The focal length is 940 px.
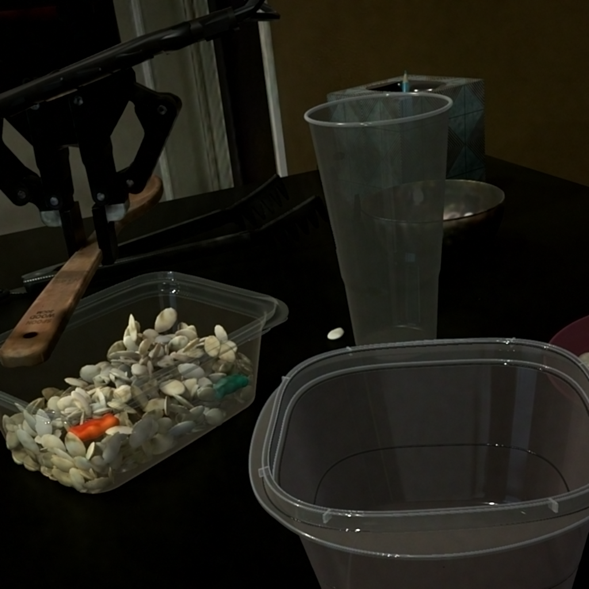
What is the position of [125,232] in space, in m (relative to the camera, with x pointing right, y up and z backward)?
(-0.186, 0.069, -1.033)

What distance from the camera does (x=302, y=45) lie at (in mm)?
1668

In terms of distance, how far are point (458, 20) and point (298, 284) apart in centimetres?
51.5

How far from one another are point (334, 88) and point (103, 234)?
3.540 feet

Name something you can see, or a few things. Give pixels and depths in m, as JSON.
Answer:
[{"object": "wooden spoon", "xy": [84, 264], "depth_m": 0.541}, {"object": "tall clear cup", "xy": [397, 133], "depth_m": 0.578}]

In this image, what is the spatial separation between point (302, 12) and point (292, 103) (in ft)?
0.648

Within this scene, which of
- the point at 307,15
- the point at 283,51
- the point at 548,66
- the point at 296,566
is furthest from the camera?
the point at 283,51

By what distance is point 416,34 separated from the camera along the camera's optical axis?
127.1cm

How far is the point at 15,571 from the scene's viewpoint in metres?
0.481

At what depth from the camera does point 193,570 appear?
1.528 ft

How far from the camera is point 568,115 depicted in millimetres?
1002

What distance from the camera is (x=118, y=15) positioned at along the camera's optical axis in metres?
2.422

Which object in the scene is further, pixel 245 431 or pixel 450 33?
pixel 450 33

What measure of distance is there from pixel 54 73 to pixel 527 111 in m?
0.776

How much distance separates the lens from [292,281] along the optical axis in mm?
830

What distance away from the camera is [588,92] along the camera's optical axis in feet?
3.153

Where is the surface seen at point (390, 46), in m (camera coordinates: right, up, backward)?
(0.138, 0.356, -1.353)

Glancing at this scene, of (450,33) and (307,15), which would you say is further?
(307,15)
